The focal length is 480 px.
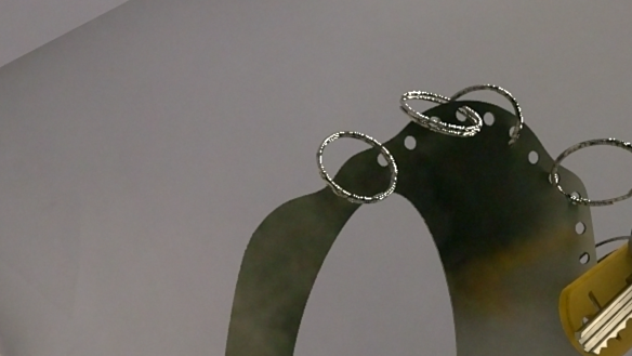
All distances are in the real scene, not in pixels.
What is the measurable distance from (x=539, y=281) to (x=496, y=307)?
1.7cm

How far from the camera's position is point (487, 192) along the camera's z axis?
0.150m

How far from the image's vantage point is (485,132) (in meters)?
0.151

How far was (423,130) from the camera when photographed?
0.478 feet

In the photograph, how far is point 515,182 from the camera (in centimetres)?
15.3

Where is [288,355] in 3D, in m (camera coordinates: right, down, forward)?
(-0.008, 0.049, 0.130)

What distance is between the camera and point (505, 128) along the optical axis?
153 mm

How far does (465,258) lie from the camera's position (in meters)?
0.147

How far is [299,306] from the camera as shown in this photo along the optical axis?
13.2cm

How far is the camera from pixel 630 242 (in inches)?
5.68

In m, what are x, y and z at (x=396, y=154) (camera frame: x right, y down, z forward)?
(0.022, -0.006, 0.143)

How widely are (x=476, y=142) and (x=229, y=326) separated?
0.090 meters

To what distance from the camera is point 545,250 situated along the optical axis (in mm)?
155

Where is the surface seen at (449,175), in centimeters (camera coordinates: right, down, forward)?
(3.8, 0.0, 14.7)
